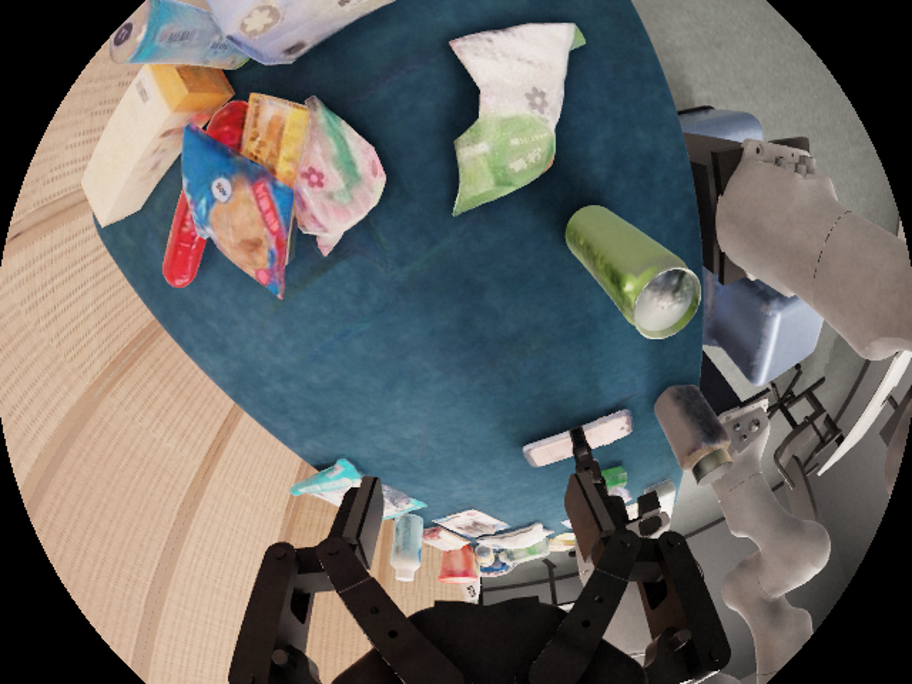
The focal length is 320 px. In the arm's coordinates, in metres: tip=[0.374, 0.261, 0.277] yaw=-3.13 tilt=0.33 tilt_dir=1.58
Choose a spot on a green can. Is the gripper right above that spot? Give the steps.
Green can: pixel (622, 247)
Where the gripper would land: (465, 274)
Offset right in the picture ≈ 0.102 m
Offset up in the picture ≈ 0.073 m
Picture right, in the arm's axes = (cos(yaw), sin(yaw)) = (cos(-3.13), sin(-3.13)) = (-1.000, -0.012)
Picture up, in the arm's axes = (-sin(yaw), cos(yaw)) = (0.012, -1.000)
Move = offset right × picture right + offset up × picture up = 0.102 × (-1.000, -0.012) + 0.073 × (0.012, -1.000) = (-0.101, -0.074) m
Goal = tip + move = (0.374, 0.261) + (-0.101, -0.074) = (0.273, 0.187) m
Distance to move = √((-0.101)² + (-0.074)²) = 0.125 m
Lined up (within 0.02 m)? 0.125 ≥ 0.02, so no
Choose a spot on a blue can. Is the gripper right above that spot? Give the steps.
Blue can: pixel (235, 57)
Where the gripper would land: (465, 274)
Offset right in the picture ≈ -0.206 m
Offset up in the picture ≈ 0.247 m
Picture right, in the arm's axes = (cos(yaw), sin(yaw)) = (cos(-3.13), sin(-3.13)) = (-1.000, -0.012)
Picture up, in the arm's axes = (-sin(yaw), cos(yaw)) = (0.012, -1.000)
Move = offset right × picture right + offset up × picture up = -0.206 × (-1.000, -0.012) + 0.247 × (0.012, -1.000) = (0.209, -0.245) m
Goal = tip + move = (0.374, 0.261) + (0.209, -0.245) = (0.583, 0.016) m
Distance to move = √(0.209² + (-0.245)²) = 0.322 m
Lined up (within 0.02 m)? 0.322 ≥ 0.02, so no
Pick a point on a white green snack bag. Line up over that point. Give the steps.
White green snack bag: pixel (505, 156)
Where the gripper would land: (465, 274)
Offset right in the picture ≈ 0.025 m
Offset up in the picture ≈ 0.122 m
Picture right, in the arm's axes = (cos(yaw), sin(yaw)) = (cos(-3.13), sin(-3.13)) = (-1.000, -0.012)
Picture up, in the arm's axes = (-sin(yaw), cos(yaw)) = (0.012, -1.000)
Move = offset right × picture right + offset up × picture up = 0.025 × (-1.000, -0.012) + 0.122 × (0.012, -1.000) = (-0.024, -0.122) m
Goal = tip + move = (0.374, 0.261) + (-0.024, -0.122) = (0.350, 0.139) m
Distance to move = √((-0.024)² + (-0.122)²) = 0.124 m
Lined up to begin with (within 0.02 m)? 0.124 ≥ 0.02, so no
